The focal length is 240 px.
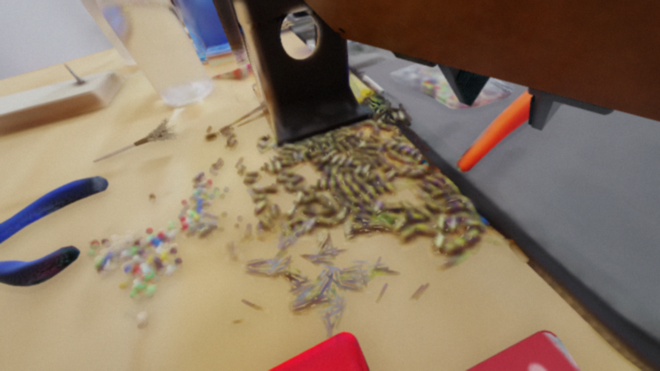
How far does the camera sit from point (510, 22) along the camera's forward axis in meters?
0.061

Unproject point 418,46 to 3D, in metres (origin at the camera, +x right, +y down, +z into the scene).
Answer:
(0.038, -0.059, 0.101)

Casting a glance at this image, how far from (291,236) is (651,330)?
0.526ft

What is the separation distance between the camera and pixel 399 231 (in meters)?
0.137

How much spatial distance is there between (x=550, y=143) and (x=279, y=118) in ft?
0.666

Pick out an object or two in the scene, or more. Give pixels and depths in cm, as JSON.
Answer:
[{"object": "clear container", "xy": [168, 55], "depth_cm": 25.2}]

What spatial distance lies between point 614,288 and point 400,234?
0.304 ft

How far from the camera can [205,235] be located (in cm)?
15.0

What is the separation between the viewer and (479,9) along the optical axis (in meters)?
0.062

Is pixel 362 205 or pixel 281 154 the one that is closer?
pixel 362 205

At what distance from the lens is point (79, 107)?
0.980 ft

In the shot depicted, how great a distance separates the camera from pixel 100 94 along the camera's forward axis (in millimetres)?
299

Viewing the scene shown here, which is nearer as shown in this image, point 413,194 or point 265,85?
point 413,194

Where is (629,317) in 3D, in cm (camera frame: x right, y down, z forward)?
(12.3, 5.4, 9.8)

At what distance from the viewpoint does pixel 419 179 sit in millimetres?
159

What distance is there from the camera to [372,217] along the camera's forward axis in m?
0.146

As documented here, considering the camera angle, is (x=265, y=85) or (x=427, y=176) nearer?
(x=427, y=176)

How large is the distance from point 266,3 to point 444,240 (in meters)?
0.181
